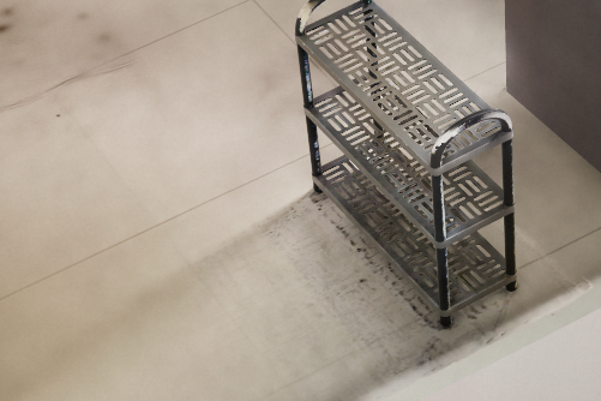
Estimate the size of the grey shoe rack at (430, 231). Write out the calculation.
Actual size ≈ 70.1 cm
Edge pixels: (295, 29), (515, 262)
Apparent size = √((515 - 295)² + (262 - 29)²) = 320 px
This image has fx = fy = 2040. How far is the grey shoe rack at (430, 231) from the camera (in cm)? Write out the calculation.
Distance = focal length · actual size / apparent size = 2040 · 70.1 / 320 = 446.9 cm
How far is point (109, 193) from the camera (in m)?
4.899
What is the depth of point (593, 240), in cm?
461.0
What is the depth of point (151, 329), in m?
4.569
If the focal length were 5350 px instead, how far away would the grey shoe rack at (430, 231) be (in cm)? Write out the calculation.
Distance = focal length · actual size / apparent size = 5350 · 70.1 / 320 = 1172.0 cm
